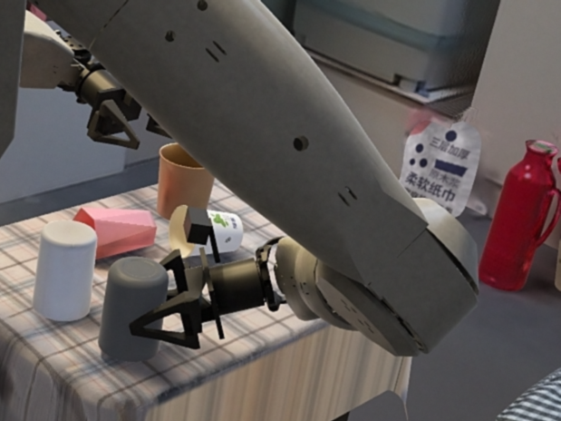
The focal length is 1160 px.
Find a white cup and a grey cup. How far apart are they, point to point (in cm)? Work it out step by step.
White cup: pixel (66, 302), depth: about 139.0 cm
Grey cup: pixel (126, 295), depth: about 128.6 cm
Offset across the image: about 8.0 cm
Depth offset = 139.0 - 128.6 = 10.4 cm
Distance = sqrt(offset across the image^2 + depth offset^2) = sqrt(8.0^2 + 10.4^2) = 13.1 cm
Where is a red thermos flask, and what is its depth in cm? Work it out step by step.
Pixel: (519, 210)
Opposite edges: (504, 290), (548, 143)
Size in the image = sqrt((548 - 504)^2 + (290 - 143)^2) = 153 px
True size: about 37.2 cm
Depth = focal length * true size / size in the image = 1160 * 37.2 / 153 = 282.0 cm
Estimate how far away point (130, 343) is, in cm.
131.4
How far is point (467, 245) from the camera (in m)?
0.871
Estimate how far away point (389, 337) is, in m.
0.863
